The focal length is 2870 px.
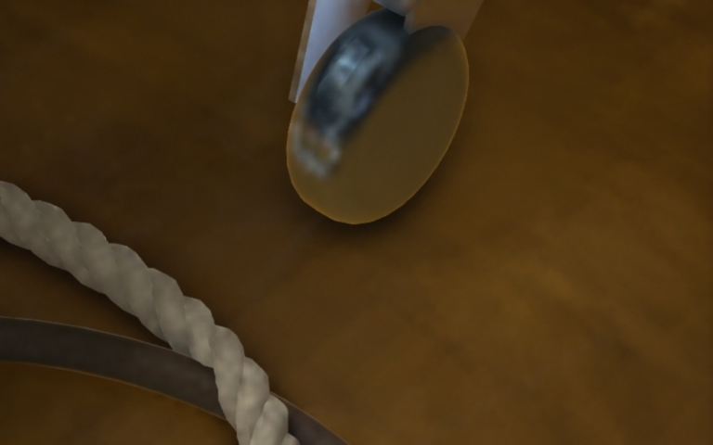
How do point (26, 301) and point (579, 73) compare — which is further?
point (579, 73)

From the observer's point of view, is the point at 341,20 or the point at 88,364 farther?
the point at 341,20

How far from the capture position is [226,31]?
691mm

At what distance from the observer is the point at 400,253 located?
634 mm

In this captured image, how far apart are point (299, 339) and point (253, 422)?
3.6 centimetres

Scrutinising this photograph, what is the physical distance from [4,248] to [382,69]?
94 mm

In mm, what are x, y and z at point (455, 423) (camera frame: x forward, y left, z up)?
(596, -21, -42)

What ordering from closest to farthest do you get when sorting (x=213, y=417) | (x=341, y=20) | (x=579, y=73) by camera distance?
1. (x=213, y=417)
2. (x=341, y=20)
3. (x=579, y=73)

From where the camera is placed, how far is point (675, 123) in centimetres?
67.2

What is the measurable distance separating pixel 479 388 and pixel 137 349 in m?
0.072

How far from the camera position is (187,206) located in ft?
2.110

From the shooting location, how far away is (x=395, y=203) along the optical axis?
635 mm

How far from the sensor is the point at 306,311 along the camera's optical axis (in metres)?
0.619

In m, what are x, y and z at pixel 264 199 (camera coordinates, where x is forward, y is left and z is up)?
(0.646, 0.021, 0.005)

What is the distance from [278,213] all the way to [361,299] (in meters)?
0.033

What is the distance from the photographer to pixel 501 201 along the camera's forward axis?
0.649 meters

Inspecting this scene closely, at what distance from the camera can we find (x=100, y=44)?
68.5 centimetres
